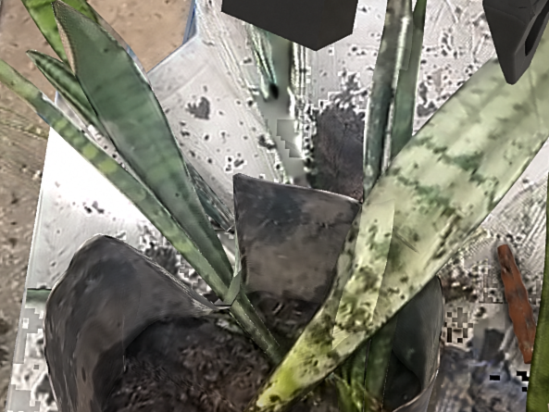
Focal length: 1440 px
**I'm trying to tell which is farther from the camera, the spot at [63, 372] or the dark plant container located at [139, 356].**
the dark plant container located at [139, 356]

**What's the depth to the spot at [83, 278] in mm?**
743 millimetres

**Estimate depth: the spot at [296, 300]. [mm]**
869 millimetres

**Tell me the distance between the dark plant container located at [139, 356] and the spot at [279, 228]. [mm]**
128 millimetres

